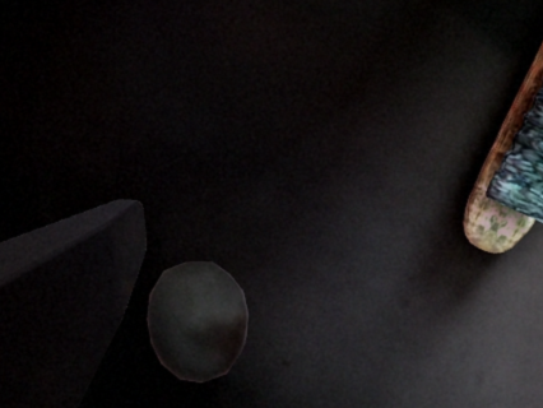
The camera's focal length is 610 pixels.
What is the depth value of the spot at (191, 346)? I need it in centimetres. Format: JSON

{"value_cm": 20.8}

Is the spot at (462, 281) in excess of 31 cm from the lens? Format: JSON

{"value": false}

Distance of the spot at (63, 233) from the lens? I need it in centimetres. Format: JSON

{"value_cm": 9.2}

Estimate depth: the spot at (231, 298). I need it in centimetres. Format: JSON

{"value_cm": 21.9}

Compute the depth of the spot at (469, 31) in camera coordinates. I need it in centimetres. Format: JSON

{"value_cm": 19.9}

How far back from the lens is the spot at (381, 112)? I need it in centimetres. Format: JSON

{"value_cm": 21.2}

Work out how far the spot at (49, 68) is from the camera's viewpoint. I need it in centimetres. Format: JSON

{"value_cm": 23.3}

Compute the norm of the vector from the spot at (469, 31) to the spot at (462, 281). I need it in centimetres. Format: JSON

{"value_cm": 8.9}

